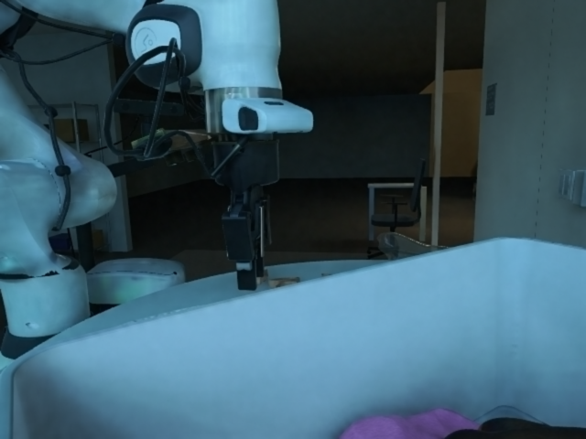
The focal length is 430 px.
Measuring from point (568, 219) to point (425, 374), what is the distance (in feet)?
5.17

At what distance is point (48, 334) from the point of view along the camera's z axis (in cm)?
61.5

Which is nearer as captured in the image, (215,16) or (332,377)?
(332,377)

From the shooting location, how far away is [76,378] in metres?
0.20

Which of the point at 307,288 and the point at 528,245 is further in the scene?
the point at 528,245

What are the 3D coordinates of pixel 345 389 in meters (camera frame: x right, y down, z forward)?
(0.036, 0.115, 0.290)

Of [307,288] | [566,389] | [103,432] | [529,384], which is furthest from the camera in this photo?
[529,384]

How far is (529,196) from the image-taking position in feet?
6.53

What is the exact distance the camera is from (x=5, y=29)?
0.68 metres

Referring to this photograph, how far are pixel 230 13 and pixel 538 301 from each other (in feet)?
1.29

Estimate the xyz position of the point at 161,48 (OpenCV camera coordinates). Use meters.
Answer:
(-0.105, -0.137, 0.344)

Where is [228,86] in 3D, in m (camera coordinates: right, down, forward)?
(-0.067, -0.137, 0.444)

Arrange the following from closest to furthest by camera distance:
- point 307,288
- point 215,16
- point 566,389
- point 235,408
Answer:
point 235,408, point 307,288, point 566,389, point 215,16

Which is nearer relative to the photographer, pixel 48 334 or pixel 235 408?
pixel 235 408

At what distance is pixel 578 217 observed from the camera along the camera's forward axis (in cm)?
152.7

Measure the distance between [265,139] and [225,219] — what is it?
3.99 inches

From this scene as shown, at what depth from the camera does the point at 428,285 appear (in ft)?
1.08

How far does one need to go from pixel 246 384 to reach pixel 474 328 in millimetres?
214

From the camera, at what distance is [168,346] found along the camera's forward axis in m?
0.22

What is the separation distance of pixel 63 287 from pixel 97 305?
408 millimetres

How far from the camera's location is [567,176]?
1.59m

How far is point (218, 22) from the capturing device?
434mm

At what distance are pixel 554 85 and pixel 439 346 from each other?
1.79 meters
